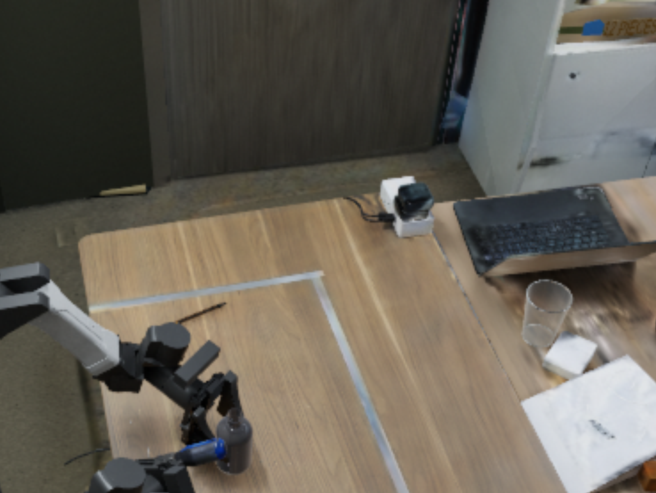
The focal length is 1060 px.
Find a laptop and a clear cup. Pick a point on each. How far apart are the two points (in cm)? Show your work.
Laptop: pixel (585, 219), depth ≈ 230.3 cm
Clear cup: pixel (539, 299), depth ≈ 206.8 cm
Difference in the image plane ≈ 24.7 cm
Depth difference = 230.3 − 206.8 = 23.5 cm
Distance = √(difference in the image plane² + depth difference²) = √(24.7² + 23.5²) = 34.1 cm
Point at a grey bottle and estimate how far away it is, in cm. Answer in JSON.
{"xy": [232, 428], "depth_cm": 173.4}
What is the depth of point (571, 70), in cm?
310.8
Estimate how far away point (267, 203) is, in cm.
363.8
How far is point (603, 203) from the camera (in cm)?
233.9
